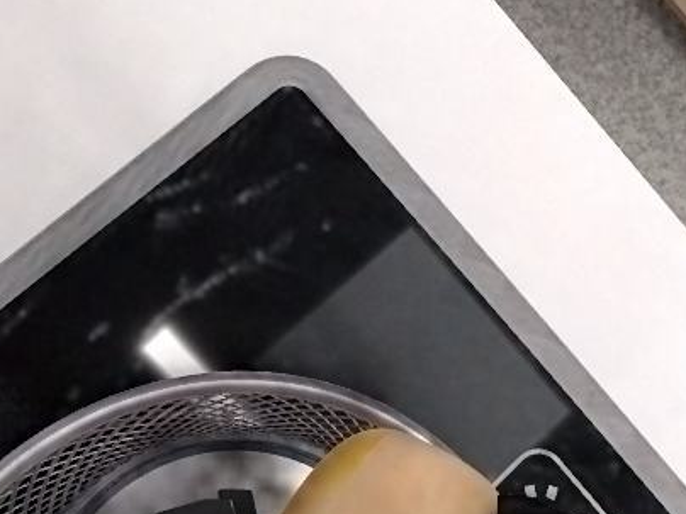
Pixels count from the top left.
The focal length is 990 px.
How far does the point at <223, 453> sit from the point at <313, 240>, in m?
0.049 metres
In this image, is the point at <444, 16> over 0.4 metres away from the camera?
no
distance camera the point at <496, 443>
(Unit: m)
0.219 metres
